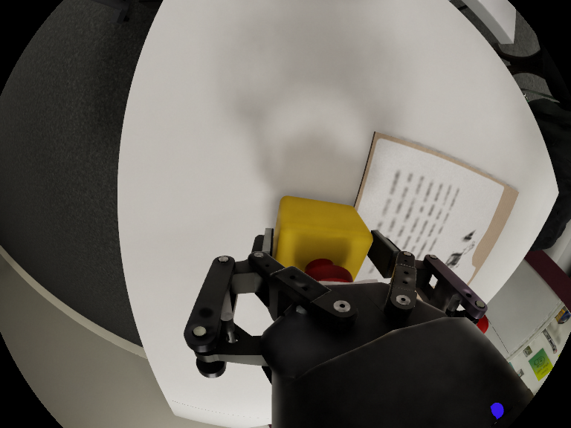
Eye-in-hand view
Prompt: Need depth of point 178,183 from the camera.
Response: ~177 mm.

Prompt: Need depth of point 357,339 from the camera.
Response: ~62 mm.

Prompt: Need depth of point 493,156 from the camera.
Response: ~164 mm.

Prompt: Need depth of point 305,315 from the camera.
Response: ~74 mm.

Prompt: Need depth of point 439,97 from the camera.
Response: ~140 mm.

